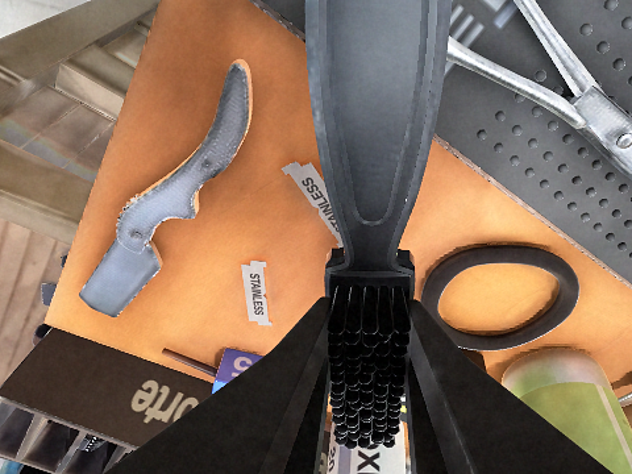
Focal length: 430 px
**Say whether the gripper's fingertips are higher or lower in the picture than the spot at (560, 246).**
Lower

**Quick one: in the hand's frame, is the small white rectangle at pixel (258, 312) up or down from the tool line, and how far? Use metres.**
0.061 m down

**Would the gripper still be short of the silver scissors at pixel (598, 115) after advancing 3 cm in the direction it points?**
Yes

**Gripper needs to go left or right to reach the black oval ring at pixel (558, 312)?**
Right

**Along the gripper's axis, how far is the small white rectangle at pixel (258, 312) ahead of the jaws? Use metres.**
0.070 m

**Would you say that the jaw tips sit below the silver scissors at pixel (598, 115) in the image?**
Yes

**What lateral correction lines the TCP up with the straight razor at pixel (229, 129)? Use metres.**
0.047 m left

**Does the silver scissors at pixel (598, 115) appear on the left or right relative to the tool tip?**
Right

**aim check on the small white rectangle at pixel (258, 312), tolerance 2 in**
No

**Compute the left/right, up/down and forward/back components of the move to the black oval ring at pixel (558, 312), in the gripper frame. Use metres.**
0.085 m right, 0.052 m down and 0.062 m forward

